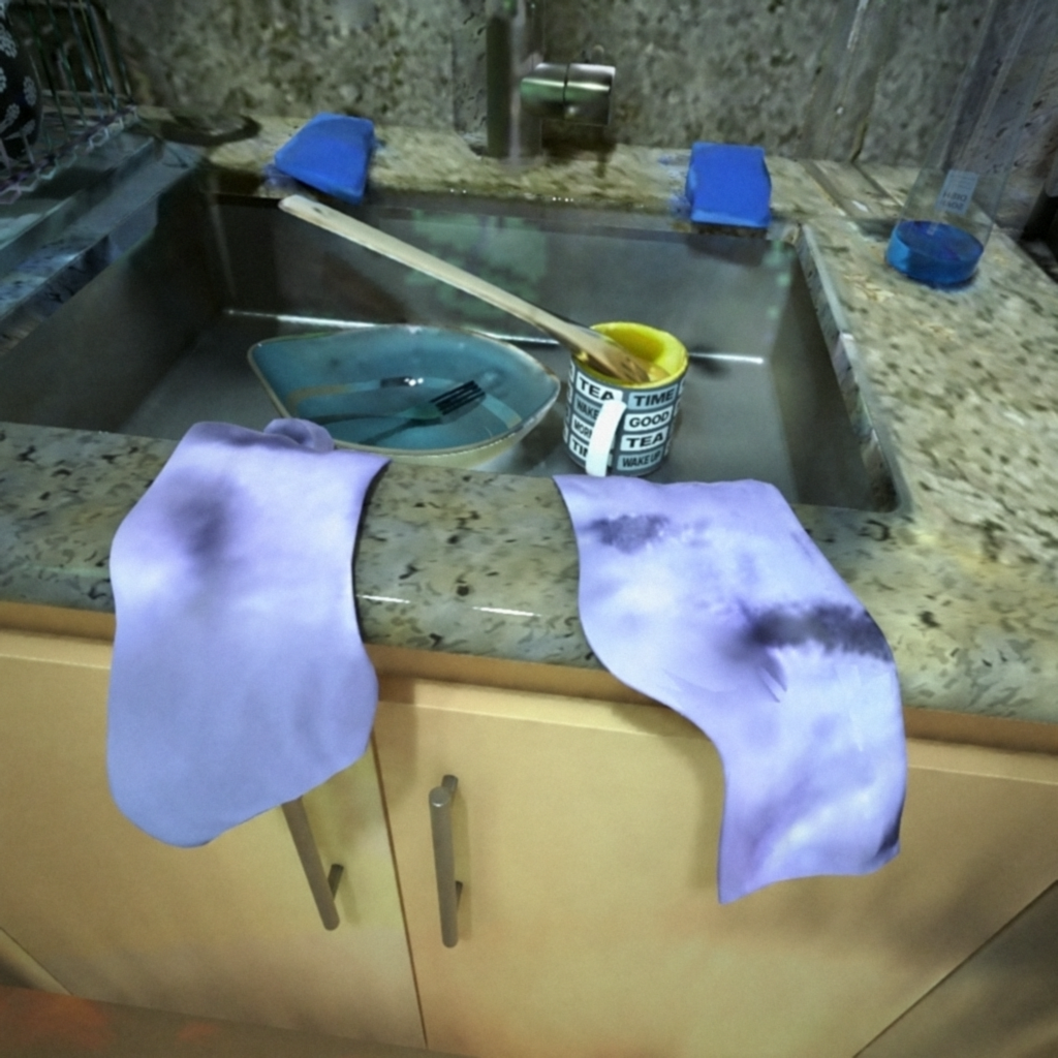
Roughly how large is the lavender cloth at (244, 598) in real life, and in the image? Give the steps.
Physical span: about 17.9 cm
Edges: (230, 828), (256, 430)
Span in the image = sqrt((256 - 230)^2 + (828 - 430)^2) = 399 px
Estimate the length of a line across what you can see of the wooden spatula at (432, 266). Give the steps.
Physical span: about 31.6 cm
Edges: (293, 195), (649, 378)
Span in the image = sqrt((649 - 293)^2 + (378 - 195)^2) = 400 px
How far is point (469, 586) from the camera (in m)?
0.328
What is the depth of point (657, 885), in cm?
52.3
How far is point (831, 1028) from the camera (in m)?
0.667
